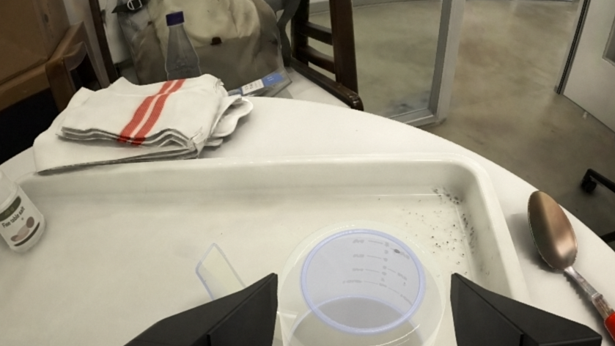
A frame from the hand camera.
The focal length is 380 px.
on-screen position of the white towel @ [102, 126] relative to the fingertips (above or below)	above
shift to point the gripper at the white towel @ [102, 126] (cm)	22.5 left; 9.7 up
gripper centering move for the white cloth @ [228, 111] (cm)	13.8 left; 11.7 up
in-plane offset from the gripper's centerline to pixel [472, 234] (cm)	7.8 right; 0.8 up
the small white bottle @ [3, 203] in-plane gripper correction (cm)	29.5 left; 3.5 up
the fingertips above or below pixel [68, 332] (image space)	above
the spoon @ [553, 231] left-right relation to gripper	right
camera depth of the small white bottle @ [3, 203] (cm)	21.6
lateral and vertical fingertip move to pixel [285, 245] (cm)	5.5 left; 0.1 up
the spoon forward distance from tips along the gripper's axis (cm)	10.5
